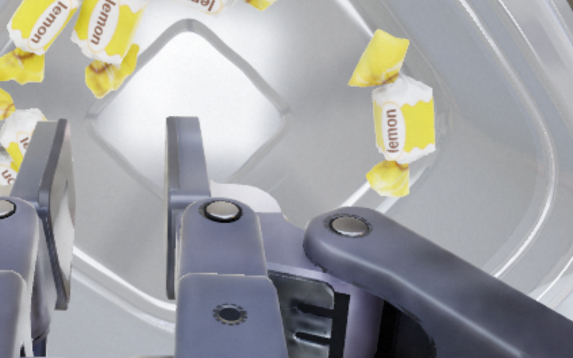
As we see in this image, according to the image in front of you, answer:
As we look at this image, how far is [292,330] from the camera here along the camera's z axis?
10.9 cm

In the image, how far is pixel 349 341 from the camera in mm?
109

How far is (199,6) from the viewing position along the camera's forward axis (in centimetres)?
18.3

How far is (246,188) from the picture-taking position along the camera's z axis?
0.126 metres

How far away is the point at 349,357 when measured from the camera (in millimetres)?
110

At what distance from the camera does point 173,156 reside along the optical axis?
0.128 meters
